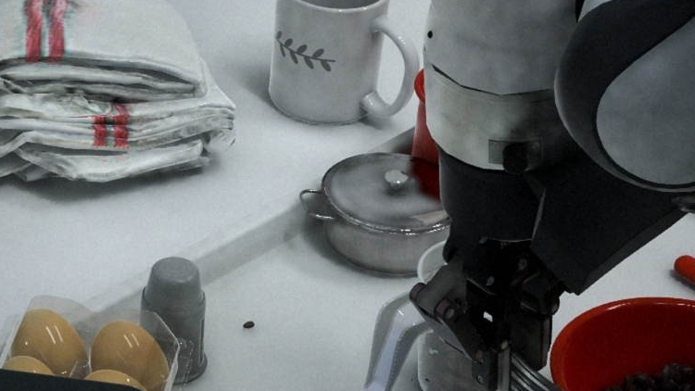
- Which is farther away in this picture, the white mug at (333, 1) or the point at (218, 339)?
- The white mug at (333, 1) is deeper.
- Estimate how far from the lens the small steel pot at (358, 237) is. A rough figure will do.
- Roughly 1.4 m.
- Checking: how far is the white folded towel at (93, 135) from my camera right now? A rough figure will do.
- Roughly 1.5 m.
- Check if the point at (631, 63) is closer to camera than the point at (166, 71).
- Yes
